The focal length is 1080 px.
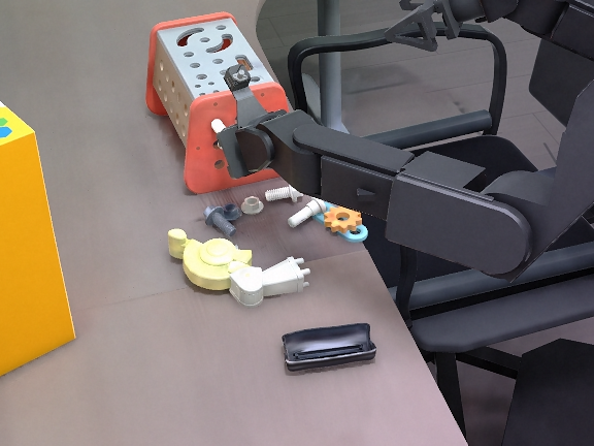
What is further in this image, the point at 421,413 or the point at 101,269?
the point at 101,269

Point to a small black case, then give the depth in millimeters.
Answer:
[306, 354], 1337 millimeters

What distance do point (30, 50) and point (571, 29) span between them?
0.973m

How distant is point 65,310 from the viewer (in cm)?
134.3

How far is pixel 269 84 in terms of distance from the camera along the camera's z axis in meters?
1.542

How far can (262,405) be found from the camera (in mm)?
1280

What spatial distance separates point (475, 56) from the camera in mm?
3329

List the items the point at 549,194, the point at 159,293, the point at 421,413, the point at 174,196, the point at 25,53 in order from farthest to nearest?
1. the point at 25,53
2. the point at 174,196
3. the point at 159,293
4. the point at 421,413
5. the point at 549,194

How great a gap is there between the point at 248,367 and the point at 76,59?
833 millimetres

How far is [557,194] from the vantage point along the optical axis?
3.709 feet

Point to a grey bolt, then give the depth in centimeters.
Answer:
[216,216], 153.2 centimeters

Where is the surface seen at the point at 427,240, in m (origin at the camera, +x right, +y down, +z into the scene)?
(0.145, 0.019, 1.202)

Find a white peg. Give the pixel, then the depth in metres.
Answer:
(319, 203), 1.536 metres

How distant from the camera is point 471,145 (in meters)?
2.141

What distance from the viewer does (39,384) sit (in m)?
1.318

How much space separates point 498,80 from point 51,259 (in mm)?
1147

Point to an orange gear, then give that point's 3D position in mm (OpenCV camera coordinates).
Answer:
(347, 224), at (70, 2, 1514)

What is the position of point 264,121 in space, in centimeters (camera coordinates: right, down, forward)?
(-4.1, -12.9, 137.8)

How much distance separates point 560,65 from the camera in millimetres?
2024

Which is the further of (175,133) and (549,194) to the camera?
(175,133)

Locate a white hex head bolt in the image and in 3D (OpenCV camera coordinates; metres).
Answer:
(277, 193), at (-0.028, -0.043, 1.578)

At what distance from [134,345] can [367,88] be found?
195.8cm
